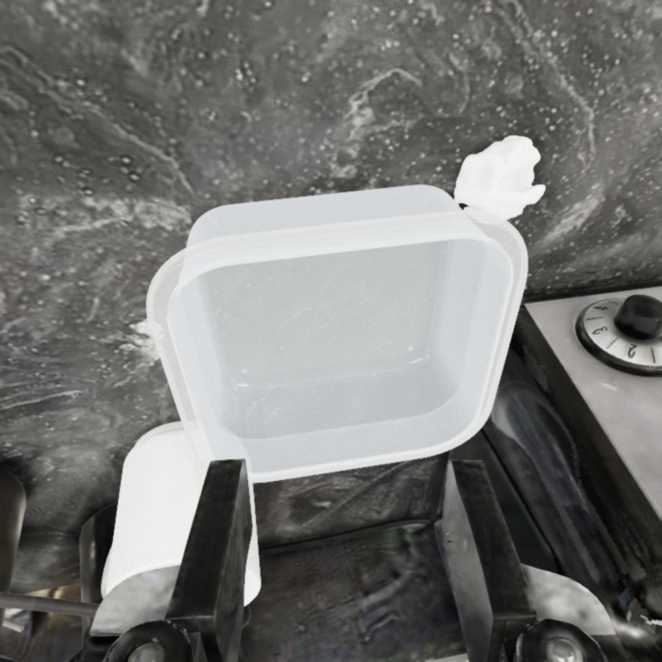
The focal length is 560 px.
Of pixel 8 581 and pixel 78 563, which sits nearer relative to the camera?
pixel 8 581

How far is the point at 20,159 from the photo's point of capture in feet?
0.714

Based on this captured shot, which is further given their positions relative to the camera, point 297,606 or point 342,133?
point 297,606

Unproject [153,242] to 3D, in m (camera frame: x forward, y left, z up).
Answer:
(0.252, 0.080, 0.040)

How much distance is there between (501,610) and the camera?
8.4 centimetres

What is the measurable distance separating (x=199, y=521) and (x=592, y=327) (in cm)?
23.1

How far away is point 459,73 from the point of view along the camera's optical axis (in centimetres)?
22.3

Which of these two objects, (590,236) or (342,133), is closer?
(342,133)

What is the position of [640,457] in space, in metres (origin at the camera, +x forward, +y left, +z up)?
(0.226, -0.124, -0.051)

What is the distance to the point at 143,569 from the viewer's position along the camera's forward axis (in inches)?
10.52

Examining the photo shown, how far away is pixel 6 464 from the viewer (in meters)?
0.338

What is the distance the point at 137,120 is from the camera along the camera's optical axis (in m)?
0.215

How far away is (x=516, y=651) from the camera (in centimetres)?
7.7

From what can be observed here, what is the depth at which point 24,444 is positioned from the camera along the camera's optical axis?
1.078ft

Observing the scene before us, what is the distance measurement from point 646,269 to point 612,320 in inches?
2.53

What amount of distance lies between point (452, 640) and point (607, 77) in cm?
37.4

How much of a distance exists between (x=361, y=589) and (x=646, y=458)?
0.914ft
